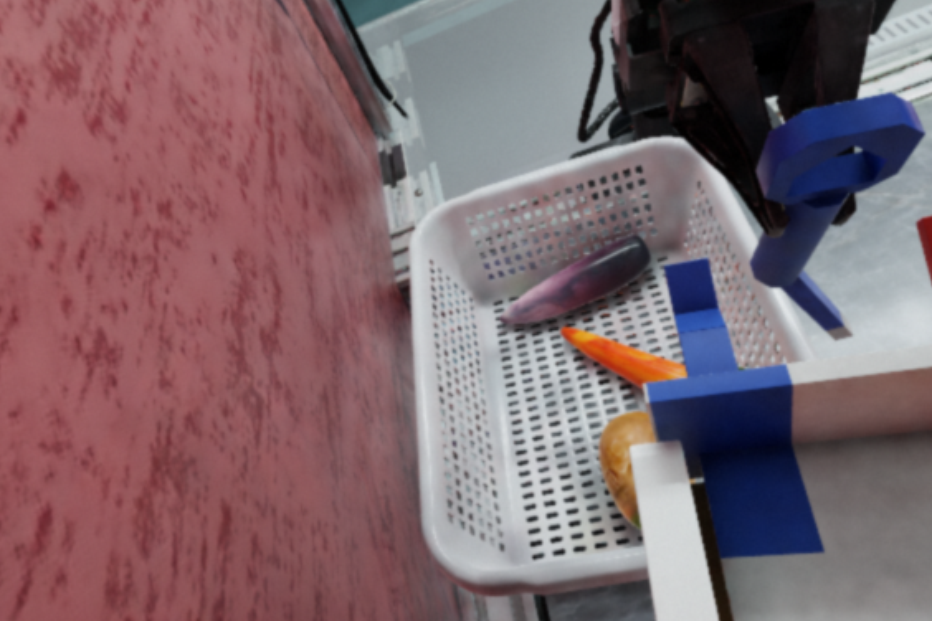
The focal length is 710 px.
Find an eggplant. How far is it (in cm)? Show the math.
Location: (585, 283)
Edges: (502, 322), (647, 249)
Size in pixels = sqrt((647 - 502)**2 + (322 - 249)**2) = 162 px
Physical size ~ 14.5 cm
Distance = focal length * physical size / size in pixels = 710 * 14.5 / 162 = 63.5 cm
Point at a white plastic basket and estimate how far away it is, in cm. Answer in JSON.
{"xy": [456, 260], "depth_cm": 67.3}
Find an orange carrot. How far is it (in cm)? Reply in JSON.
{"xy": [643, 369], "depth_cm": 55.9}
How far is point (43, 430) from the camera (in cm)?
21.5
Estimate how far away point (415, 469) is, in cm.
58.8
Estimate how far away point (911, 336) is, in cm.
53.0
